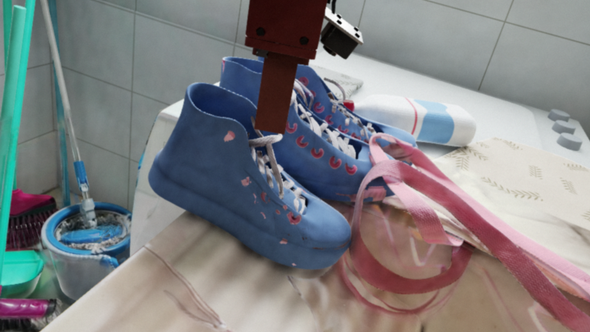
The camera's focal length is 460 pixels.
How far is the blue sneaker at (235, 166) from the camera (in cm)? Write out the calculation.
True size ≈ 20.1 cm
Opposite edges: (173, 130), (351, 233)
Apparent size = √((351 - 173)² + (233 - 130)²) = 206 px
Distance from the camera = focal length · true size / apparent size = 460 · 20.1 / 206 = 44.9 cm
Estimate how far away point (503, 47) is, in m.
1.113
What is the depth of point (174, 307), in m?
0.362
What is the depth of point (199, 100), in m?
0.418
